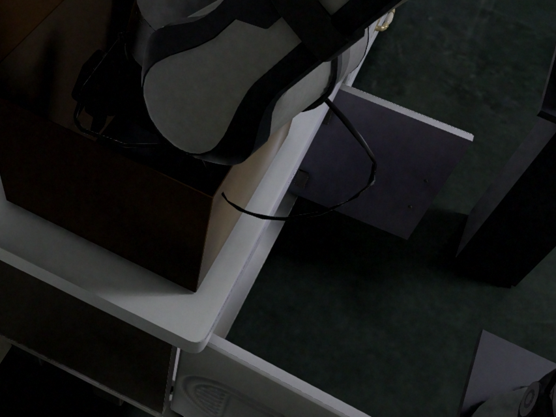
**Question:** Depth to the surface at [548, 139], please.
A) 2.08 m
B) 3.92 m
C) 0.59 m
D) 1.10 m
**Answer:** D

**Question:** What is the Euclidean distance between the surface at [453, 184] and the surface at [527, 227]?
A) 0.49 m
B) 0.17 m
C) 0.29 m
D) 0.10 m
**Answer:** C

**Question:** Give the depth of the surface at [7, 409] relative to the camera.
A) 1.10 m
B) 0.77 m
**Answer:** A

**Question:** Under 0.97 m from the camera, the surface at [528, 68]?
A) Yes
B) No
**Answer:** B

